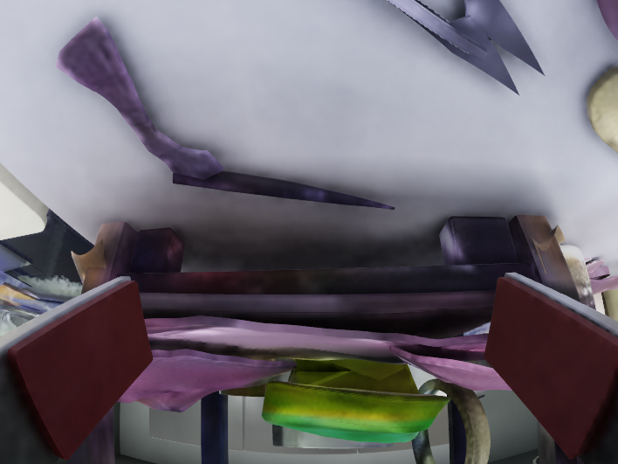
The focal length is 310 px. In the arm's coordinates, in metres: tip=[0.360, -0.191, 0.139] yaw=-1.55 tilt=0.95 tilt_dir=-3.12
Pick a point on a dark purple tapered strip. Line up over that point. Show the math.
Dark purple tapered strip: pixel (245, 182)
Where the gripper would land: (315, 102)
Gap right in the image ≈ -0.033 m
Gap up in the image ≈ -0.037 m
Image right, in the arm's axes = (cos(yaw), sin(yaw)) = (cos(-1.55), sin(-1.55)) = (0.021, -1.000)
Image up, in the arm's axes = (-sin(yaw), cos(yaw)) = (1.000, 0.021)
Move = gap right * image right + gap up * image up = -0.033 * (0.021, -1.000) + (-0.037) * (1.000, 0.021) = (-0.038, 0.032) m
Goal = tip + move = (0.360, -0.191) + (-0.038, 0.032) = (0.322, -0.159) m
Distance to move = sqrt((-0.038)^2 + 0.032^2) = 0.050 m
Already lined up (within 0.02 m)? 0.050 >= 0.02, so no
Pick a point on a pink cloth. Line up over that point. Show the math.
Pink cloth: pixel (291, 328)
Where the gripper would land: (315, 102)
Gap right in the image ≈ -0.010 m
Gap up in the image ≈ -0.040 m
Image right, in the arm's axes = (cos(yaw), sin(yaw)) = (cos(-1.55), sin(-1.55)) = (0.021, -1.000)
Image up, in the arm's axes = (-sin(yaw), cos(yaw)) = (1.000, 0.021)
Move = gap right * image right + gap up * image up = -0.010 * (0.021, -1.000) + (-0.040) * (1.000, 0.021) = (-0.040, 0.009) m
Goal = tip + move = (0.360, -0.191) + (-0.040, 0.009) = (0.320, -0.182) m
Distance to move = sqrt((-0.040)^2 + 0.009^2) = 0.041 m
Already lined up (within 0.02 m)? 0.041 >= 0.02, so no
